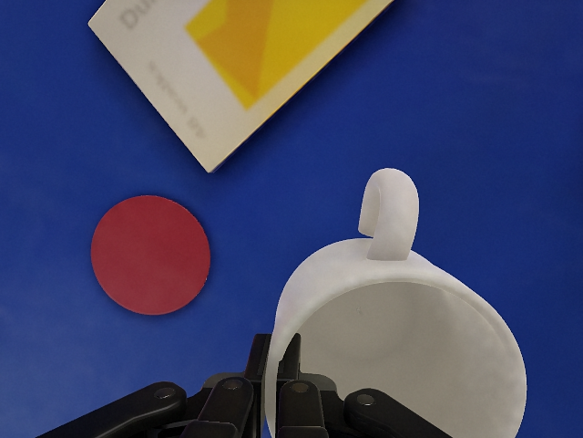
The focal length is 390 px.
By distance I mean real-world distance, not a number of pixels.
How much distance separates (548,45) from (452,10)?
0.07 meters

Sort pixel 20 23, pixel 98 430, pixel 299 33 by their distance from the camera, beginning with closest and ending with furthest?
pixel 98 430
pixel 299 33
pixel 20 23

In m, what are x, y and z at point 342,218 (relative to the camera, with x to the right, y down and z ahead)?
(0.037, 0.000, 0.281)

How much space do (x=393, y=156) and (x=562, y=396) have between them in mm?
218

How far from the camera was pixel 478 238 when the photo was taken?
277 mm

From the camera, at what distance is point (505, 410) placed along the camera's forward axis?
0.14m

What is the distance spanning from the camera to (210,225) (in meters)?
0.29

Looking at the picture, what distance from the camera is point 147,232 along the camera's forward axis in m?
0.29

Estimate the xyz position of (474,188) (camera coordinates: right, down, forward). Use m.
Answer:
(0.129, -0.022, 0.274)

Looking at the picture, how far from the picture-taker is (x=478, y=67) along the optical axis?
0.26 m

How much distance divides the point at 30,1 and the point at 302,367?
30.9 centimetres

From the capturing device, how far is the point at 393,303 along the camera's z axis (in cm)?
21.4

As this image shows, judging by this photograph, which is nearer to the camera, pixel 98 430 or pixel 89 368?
pixel 98 430

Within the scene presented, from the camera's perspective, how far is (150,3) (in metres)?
0.26

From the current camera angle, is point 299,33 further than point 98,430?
Yes

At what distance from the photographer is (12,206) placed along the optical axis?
0.960 ft

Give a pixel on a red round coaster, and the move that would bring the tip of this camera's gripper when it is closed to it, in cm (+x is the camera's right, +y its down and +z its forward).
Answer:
[160, 238], offset (-9.1, -4.2, 12.7)

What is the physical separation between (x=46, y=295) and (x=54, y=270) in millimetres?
21
